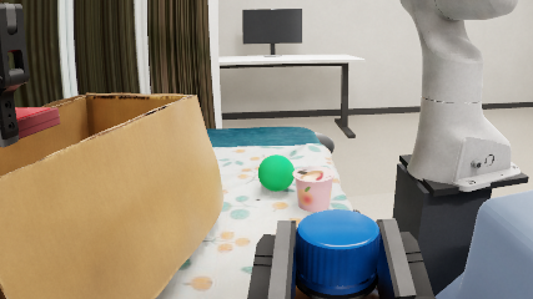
To line up with the green round ball located at (272, 166), the gripper must shift left.
The distance from the fingertips to the pink round container located at (320, 181) is 36 centimetres.
From where the picture was taken, the green round ball located at (272, 166) is about 54 centimetres away.
